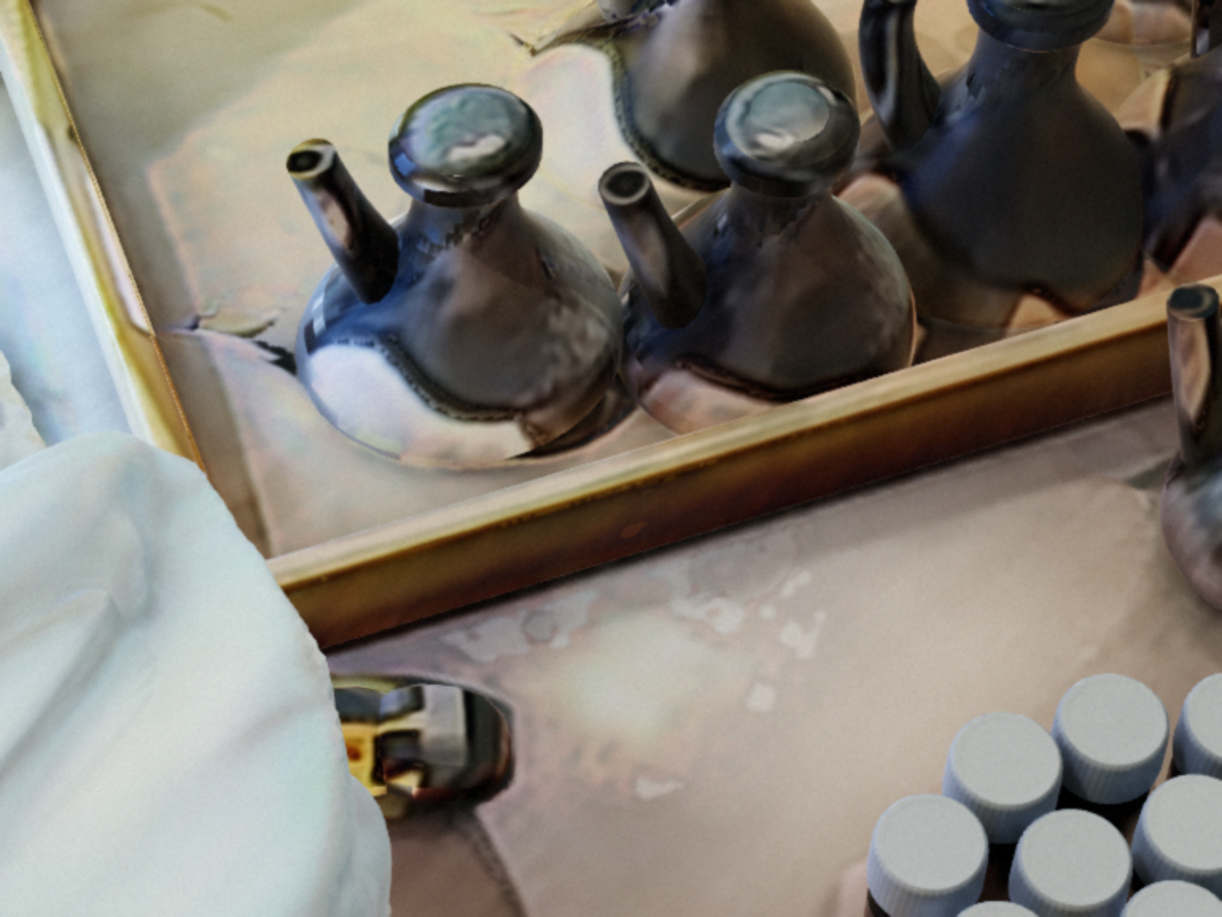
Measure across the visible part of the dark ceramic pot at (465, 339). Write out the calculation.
Real span ≈ 8.0 cm
Edge pixels: (294, 344), (574, 234)
Span in the image = √((574 - 294)² + (344 - 234)²) = 301 px
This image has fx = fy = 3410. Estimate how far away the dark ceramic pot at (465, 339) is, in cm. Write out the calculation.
Depth = focal length · real span / span in the image = 3410 · 8.0 / 301 = 90.6 cm
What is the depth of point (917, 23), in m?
0.982
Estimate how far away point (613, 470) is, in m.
0.860
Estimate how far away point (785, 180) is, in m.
0.834
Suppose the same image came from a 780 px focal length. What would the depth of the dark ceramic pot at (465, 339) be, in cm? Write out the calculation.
Depth = focal length · real span / span in the image = 780 · 8.0 / 301 = 20.7 cm
